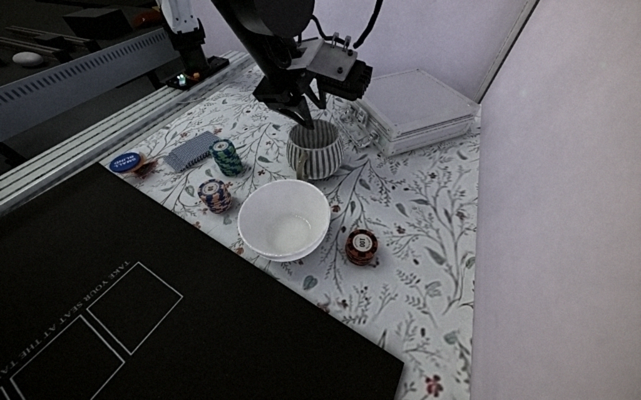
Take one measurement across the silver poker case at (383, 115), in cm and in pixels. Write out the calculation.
Physical size ≈ 25.3 cm
Endpoints: (342, 128), (460, 93)
Size in pixels = √((460 - 342)² + (128 - 93)²) = 123 px
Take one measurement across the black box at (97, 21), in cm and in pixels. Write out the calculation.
Physical size ≈ 12.5 cm
Endpoints: (97, 8), (97, 39)
Size in pixels = 39 - 8 = 31 px
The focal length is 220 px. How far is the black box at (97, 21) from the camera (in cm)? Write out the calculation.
Depth = focal length × physical size / size in pixels = 220 × 12.5 / 31 = 88.7 cm
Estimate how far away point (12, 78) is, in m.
0.646
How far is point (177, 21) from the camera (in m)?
0.489
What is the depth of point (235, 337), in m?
0.249
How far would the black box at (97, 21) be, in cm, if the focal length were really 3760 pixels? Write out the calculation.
Depth = focal length × physical size / size in pixels = 3760 × 12.5 / 31 = 1516.1 cm
